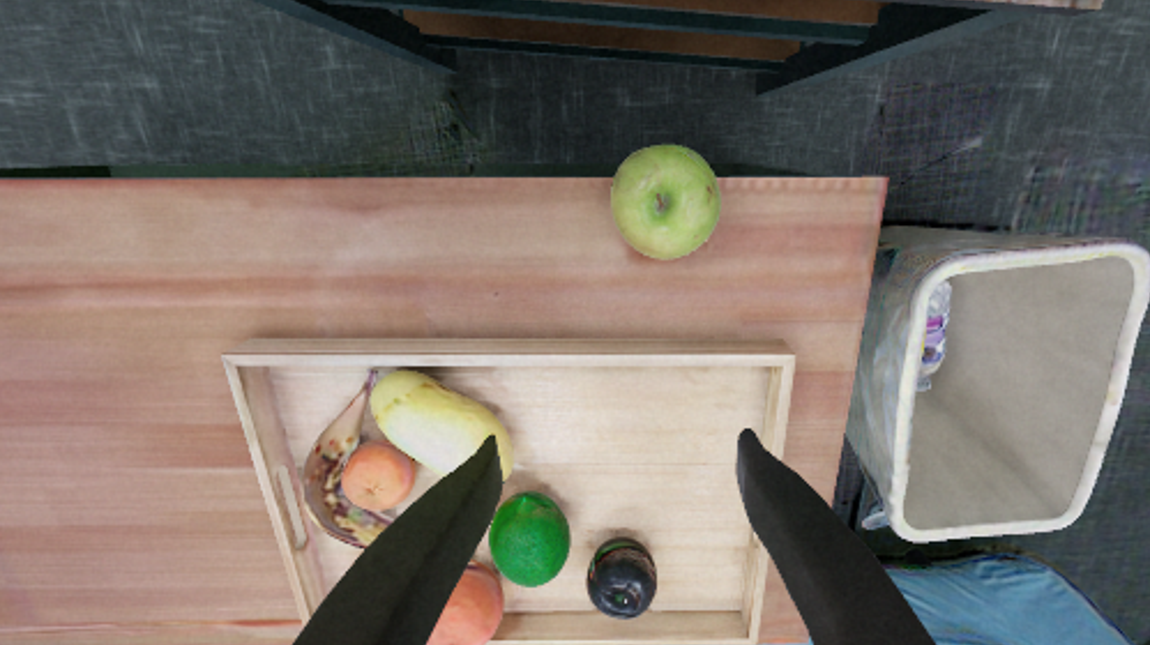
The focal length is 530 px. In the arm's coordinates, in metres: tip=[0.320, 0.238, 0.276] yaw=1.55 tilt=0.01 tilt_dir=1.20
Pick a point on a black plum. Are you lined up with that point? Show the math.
Black plum: at (628, 572)
Going straight down, the gripper lands at: (621, 297)
Gap right in the image ~ 0.004 m
Gap up in the image ~ -0.217 m
Image right, in the arm's axes = (cos(yaw), sin(yaw)) = (cos(1.55), sin(1.55)) = (0.021, 1.000)
Image up, in the arm's axes = (-sin(yaw), cos(yaw)) = (-1.000, 0.021)
Move = gap right * image right + gap up * image up = 0.004 * (0.021, 1.000) + (-0.217) * (-1.000, 0.021) = (0.217, -0.001) m
Goal = tip + move = (0.320, 0.238) + (0.217, -0.001) = (0.537, 0.237) m
Distance to move = sqrt(0.217**2 + (-0.001)**2) = 0.217 m
Lined up (within 0.02 m)? 0.217 >= 0.02, so no
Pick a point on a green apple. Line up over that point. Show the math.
Green apple: at (685, 199)
Going straight down, the gripper lands at: (621, 297)
Gap right in the image ~ 0.037 m
Gap up in the image ~ 0.078 m
Image right, in the arm's axes = (cos(yaw), sin(yaw)) = (cos(1.55), sin(1.55)) = (0.021, 1.000)
Image up, in the arm's axes = (-sin(yaw), cos(yaw)) = (-1.000, 0.021)
Move = gap right * image right + gap up * image up = 0.037 * (0.021, 1.000) + 0.078 * (-1.000, 0.021) = (-0.077, 0.039) m
Goal = tip + move = (0.320, 0.238) + (-0.077, 0.039) = (0.243, 0.277) m
Distance to move = sqrt((-0.077)**2 + 0.039**2) = 0.086 m
Lined up already (within 0.02 m)? 0.086 >= 0.02, so no
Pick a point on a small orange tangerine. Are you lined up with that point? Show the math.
Small orange tangerine: at (369, 468)
Going straight down, the gripper lands at: (621, 297)
Gap right in the image ~ -0.194 m
Gap up in the image ~ -0.122 m
Image right, in the arm's axes = (cos(yaw), sin(yaw)) = (cos(1.55), sin(1.55)) = (0.021, 1.000)
Image up, in the arm's axes = (-sin(yaw), cos(yaw)) = (-1.000, 0.021)
Move = gap right * image right + gap up * image up = -0.194 * (0.021, 1.000) + (-0.122) * (-1.000, 0.021) = (0.118, -0.197) m
Goal = tip + move = (0.320, 0.238) + (0.118, -0.197) = (0.438, 0.041) m
Distance to move = sqrt(0.118**2 + (-0.197)**2) = 0.230 m
Lined up (within 0.02 m)? 0.230 >= 0.02, so no
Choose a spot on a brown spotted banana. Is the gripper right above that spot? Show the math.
Brown spotted banana: at (344, 519)
Going straight down, the gripper lands at: (621, 297)
Gap right in the image ~ -0.227 m
Gap up in the image ~ -0.176 m
Image right, in the arm's axes = (cos(yaw), sin(yaw)) = (cos(1.55), sin(1.55)) = (0.021, 1.000)
Image up, in the arm's axes = (-sin(yaw), cos(yaw)) = (-1.000, 0.021)
Move = gap right * image right + gap up * image up = -0.227 * (0.021, 1.000) + (-0.176) * (-1.000, 0.021) = (0.171, -0.231) m
Goal = tip + move = (0.320, 0.238) + (0.171, -0.231) = (0.491, 0.007) m
Distance to move = sqrt(0.171**2 + (-0.231)**2) = 0.287 m
Lined up (within 0.02 m)? 0.287 >= 0.02, so no
